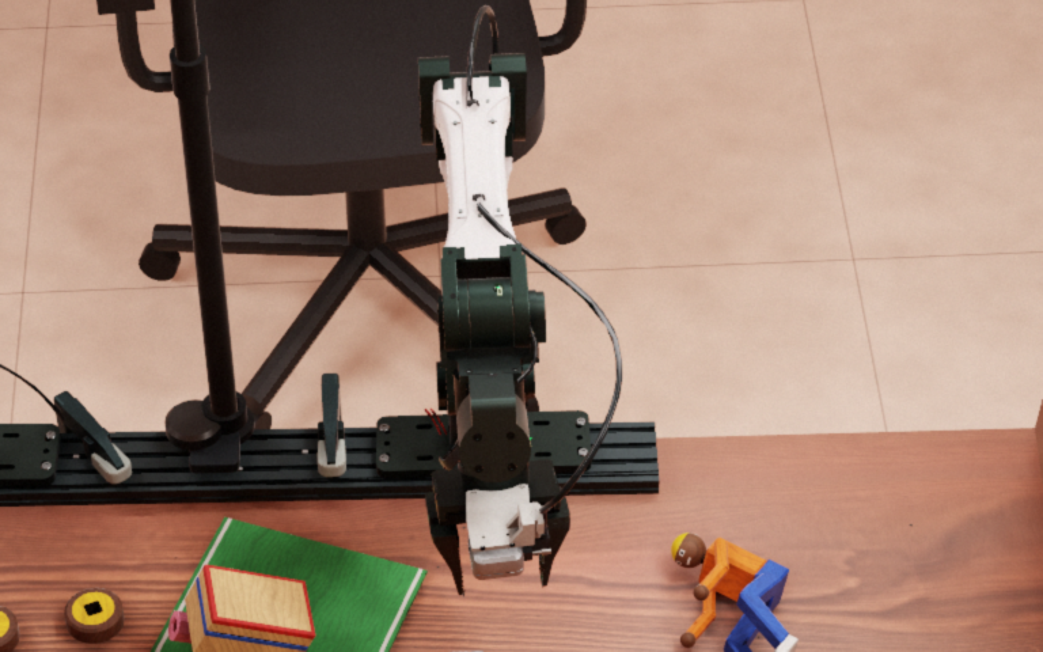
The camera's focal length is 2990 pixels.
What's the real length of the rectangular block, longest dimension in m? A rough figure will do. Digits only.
0.1

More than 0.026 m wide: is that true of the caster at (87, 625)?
yes

